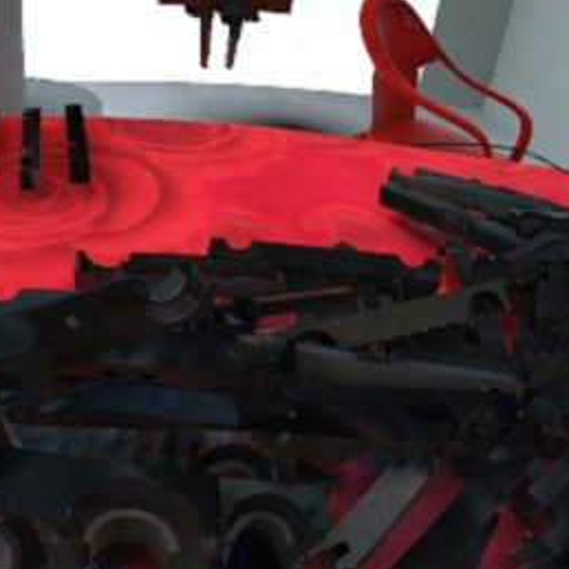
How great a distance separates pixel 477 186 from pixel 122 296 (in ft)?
1.646

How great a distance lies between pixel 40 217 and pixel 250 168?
0.900 ft

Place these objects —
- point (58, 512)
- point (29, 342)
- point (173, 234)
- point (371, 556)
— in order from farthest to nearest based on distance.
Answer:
1. point (173, 234)
2. point (371, 556)
3. point (29, 342)
4. point (58, 512)

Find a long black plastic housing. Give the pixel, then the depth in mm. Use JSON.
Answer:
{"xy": [76, 131], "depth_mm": 722}

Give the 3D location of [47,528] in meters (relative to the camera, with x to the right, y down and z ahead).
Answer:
(-0.061, 0.065, 0.137)

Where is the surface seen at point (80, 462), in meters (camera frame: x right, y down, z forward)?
(-0.059, 0.052, 0.159)

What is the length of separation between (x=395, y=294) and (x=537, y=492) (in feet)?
0.625

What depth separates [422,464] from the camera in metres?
0.355

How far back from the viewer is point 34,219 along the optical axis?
0.538 m

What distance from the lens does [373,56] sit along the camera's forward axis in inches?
49.84

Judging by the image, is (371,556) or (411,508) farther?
(411,508)

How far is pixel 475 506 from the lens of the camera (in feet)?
1.016

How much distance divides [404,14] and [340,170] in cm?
95.5

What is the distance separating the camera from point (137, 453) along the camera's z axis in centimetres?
21.8

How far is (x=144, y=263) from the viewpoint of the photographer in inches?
18.17

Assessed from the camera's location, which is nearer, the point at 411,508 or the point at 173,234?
the point at 411,508

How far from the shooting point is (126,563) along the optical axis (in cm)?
28.6

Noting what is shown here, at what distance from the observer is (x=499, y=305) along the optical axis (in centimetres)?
46.6
